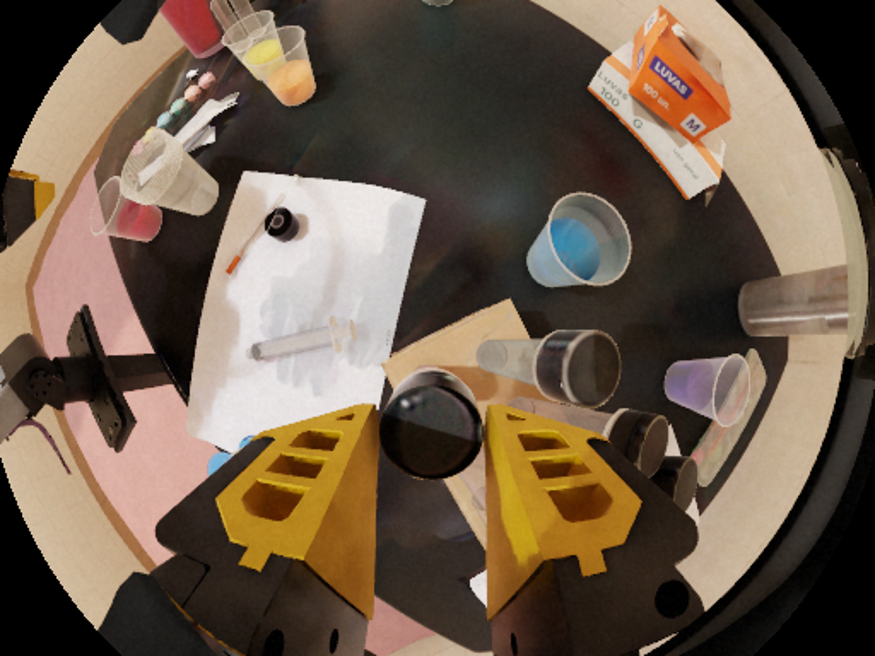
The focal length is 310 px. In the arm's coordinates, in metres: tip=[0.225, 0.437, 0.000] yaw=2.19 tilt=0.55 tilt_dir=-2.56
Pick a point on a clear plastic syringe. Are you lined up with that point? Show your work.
Clear plastic syringe: at (291, 342)
Spot straight below the gripper: (430, 385)
Error right in the image ~ -0.122 m
Error up in the image ~ 0.017 m
Image right, in the arm's axes = (cos(yaw), sin(yaw)) = (cos(2.19), sin(2.19)) = (-0.580, 0.814)
Image up, in the arm's axes = (-sin(yaw), cos(yaw)) = (-0.814, -0.580)
Move = error right * image right + error up * image up = -0.122 * (-0.580, 0.814) + 0.017 * (-0.814, -0.580) = (0.057, -0.109) m
New position = tip + move = (0.225, 0.437) + (0.057, -0.109) = (0.282, 0.328) m
Length of the move = sqrt(0.057**2 + (-0.109)**2) = 0.123 m
Lined up (within 0.02 m)? 0.123 >= 0.02, so no
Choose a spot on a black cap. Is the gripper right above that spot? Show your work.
Black cap: at (277, 219)
Spot straight below the gripper: (430, 385)
Error right in the image ~ -0.145 m
Error up in the image ~ 0.131 m
Image right, in the arm's axes = (cos(yaw), sin(yaw)) = (cos(2.19), sin(2.19)) = (-0.580, 0.814)
Image up, in the arm's axes = (-sin(yaw), cos(yaw)) = (-0.814, -0.580)
Move = error right * image right + error up * image up = -0.145 * (-0.580, 0.814) + 0.131 * (-0.814, -0.580) = (-0.023, -0.194) m
New position = tip + move = (0.225, 0.437) + (-0.023, -0.194) = (0.202, 0.243) m
Length of the move = sqrt((-0.023)**2 + (-0.194)**2) = 0.195 m
Lined up (within 0.02 m)? 0.195 >= 0.02, so no
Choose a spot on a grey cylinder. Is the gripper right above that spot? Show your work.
Grey cylinder: at (757, 299)
Spot straight below the gripper: (430, 385)
Error right in the image ~ 0.414 m
Error up in the image ~ 0.071 m
Image right, in the arm's axes = (cos(yaw), sin(yaw)) = (cos(2.19), sin(2.19)) = (-0.580, 0.814)
Image up, in the arm's axes = (-sin(yaw), cos(yaw)) = (-0.814, -0.580)
Move = error right * image right + error up * image up = 0.414 * (-0.580, 0.814) + 0.071 * (-0.814, -0.580) = (-0.298, 0.296) m
New position = tip + move = (0.225, 0.437) + (-0.298, 0.296) = (-0.073, 0.733) m
Length of the move = sqrt((-0.298)**2 + 0.296**2) = 0.420 m
Lined up (within 0.02 m)? 0.420 >= 0.02, so no
